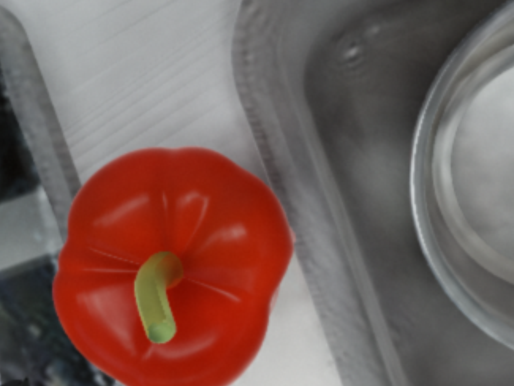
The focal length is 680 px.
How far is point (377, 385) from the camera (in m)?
0.18
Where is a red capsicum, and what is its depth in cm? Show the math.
Location: (155, 241)
Edges: (68, 237), (275, 306)
Span in pixels = √((275 − 68)² + (306 − 237)²) = 218 px
Actual span ≈ 4.3 cm
Distance = focal length × actual span ÷ span in pixels = 680 × 4.3 ÷ 218 = 13.4 cm
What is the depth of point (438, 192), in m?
0.23
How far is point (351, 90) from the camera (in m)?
0.24
